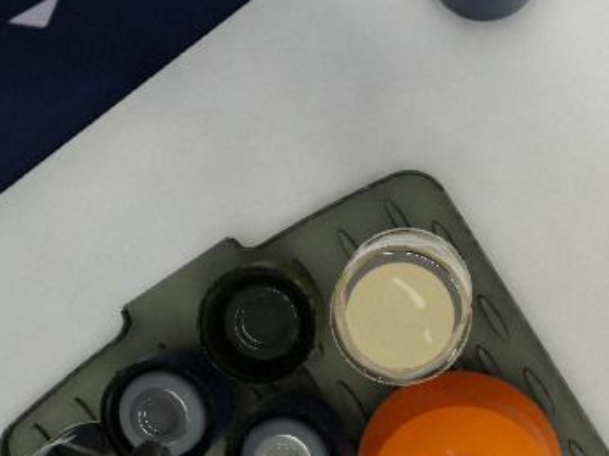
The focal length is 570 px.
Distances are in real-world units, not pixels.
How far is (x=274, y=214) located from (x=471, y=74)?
137mm

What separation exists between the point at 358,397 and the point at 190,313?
0.112 meters

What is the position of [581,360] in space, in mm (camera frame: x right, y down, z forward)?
(158, 76, 305)

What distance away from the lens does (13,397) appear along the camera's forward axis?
0.380 meters

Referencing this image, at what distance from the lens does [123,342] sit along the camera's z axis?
0.362m

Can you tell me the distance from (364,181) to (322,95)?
0.054 metres

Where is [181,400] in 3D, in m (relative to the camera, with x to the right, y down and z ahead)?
(-0.065, 0.093, 0.315)

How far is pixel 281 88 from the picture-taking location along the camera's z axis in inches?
13.32

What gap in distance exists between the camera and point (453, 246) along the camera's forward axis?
0.314m

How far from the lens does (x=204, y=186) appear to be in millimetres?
350

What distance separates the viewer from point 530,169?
309mm

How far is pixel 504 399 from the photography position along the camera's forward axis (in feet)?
0.951

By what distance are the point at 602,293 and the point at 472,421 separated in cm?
10.7

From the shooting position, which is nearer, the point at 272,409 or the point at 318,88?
the point at 272,409

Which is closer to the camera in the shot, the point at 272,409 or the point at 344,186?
the point at 272,409

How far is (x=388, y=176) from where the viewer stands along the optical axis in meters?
0.318

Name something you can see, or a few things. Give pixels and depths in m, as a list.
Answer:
- olive lid (241, 309): 0.320 m
- amber drinking glass (409, 320): 0.247 m
- navy lid (279, 430): 0.308 m
